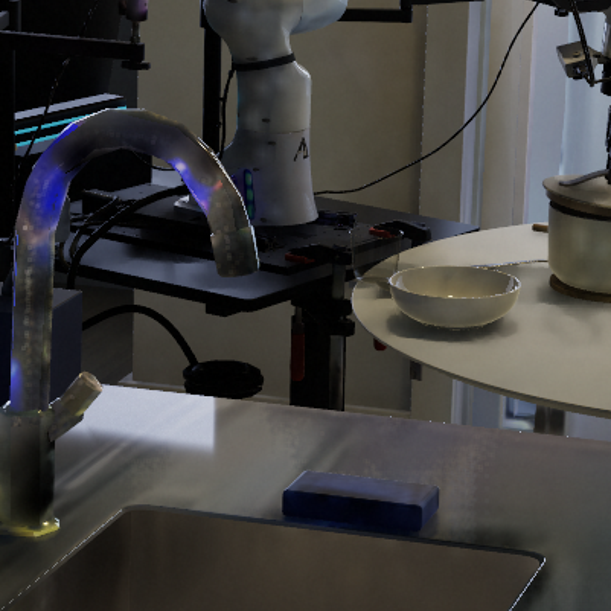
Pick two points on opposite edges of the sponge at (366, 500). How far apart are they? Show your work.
Actual size ≈ 13.8 cm
Opposite edges: (283, 491), (436, 509)
Size in pixels = √((436 − 283)² + (509 − 491)²) = 154 px
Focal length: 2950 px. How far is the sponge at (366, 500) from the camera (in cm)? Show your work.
Distance = focal length × actual size / size in pixels = 2950 × 13.8 / 154 = 264.4 cm
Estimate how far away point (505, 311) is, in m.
3.980
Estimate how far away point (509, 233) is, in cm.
454.1
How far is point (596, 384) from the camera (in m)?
3.752
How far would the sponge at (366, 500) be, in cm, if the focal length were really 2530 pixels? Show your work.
Distance = focal length × actual size / size in pixels = 2530 × 13.8 / 154 = 226.7 cm
